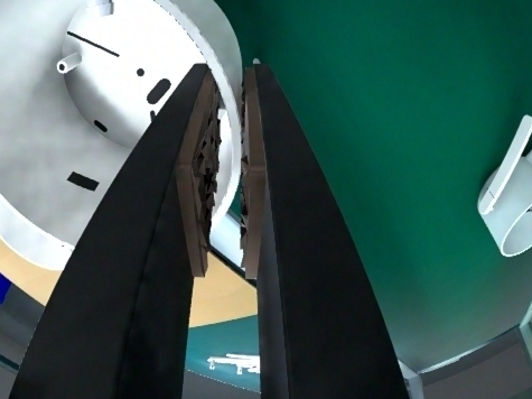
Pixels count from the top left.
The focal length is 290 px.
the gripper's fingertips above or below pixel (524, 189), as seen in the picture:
above
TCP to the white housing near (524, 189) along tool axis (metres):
0.055
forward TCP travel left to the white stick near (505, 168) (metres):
0.072
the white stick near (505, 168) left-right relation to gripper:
right
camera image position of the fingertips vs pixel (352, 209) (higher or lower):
higher
